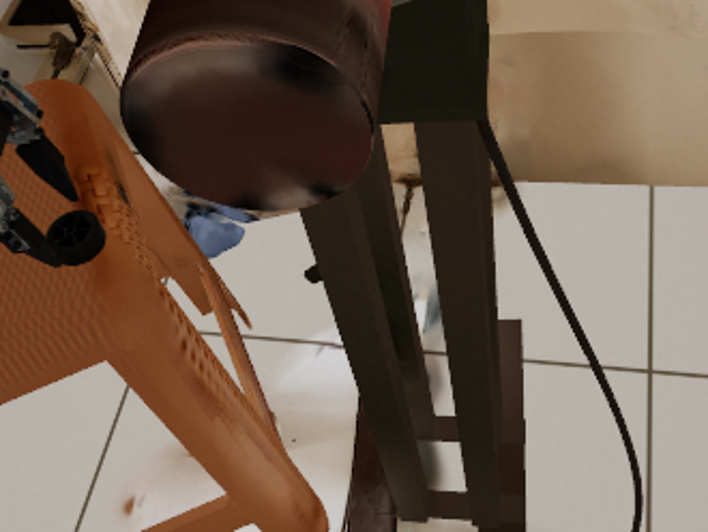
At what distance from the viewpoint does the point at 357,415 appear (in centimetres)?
104.1

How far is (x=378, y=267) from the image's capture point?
73.6 cm

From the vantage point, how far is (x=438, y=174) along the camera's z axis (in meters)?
0.489

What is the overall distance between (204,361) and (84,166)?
0.597ft

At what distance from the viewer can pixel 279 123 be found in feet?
0.870

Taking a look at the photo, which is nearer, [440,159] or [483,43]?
[483,43]

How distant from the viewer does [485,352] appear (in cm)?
64.1

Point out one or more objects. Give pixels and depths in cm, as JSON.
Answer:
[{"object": "small black wheel", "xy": [65, 239], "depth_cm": 62.2}, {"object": "black power cord", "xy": [496, 153], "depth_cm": 48.5}, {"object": "dark red cylinder", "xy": [226, 43], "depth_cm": 24.2}]

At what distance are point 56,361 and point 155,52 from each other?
1.357ft

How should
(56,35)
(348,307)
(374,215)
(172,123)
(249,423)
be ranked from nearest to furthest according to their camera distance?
(172,123) → (348,307) → (374,215) → (249,423) → (56,35)

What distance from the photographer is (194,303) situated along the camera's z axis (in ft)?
3.722

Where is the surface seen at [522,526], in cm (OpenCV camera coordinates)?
(17.7, 27.5, 93.4)

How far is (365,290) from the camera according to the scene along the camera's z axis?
0.592 m

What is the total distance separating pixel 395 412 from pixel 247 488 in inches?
6.81

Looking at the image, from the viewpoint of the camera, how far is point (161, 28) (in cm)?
25.2

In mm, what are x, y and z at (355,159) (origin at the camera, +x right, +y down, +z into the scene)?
(0, -33, 276)

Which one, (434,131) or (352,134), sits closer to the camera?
(352,134)

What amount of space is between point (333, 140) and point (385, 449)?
1.880 feet
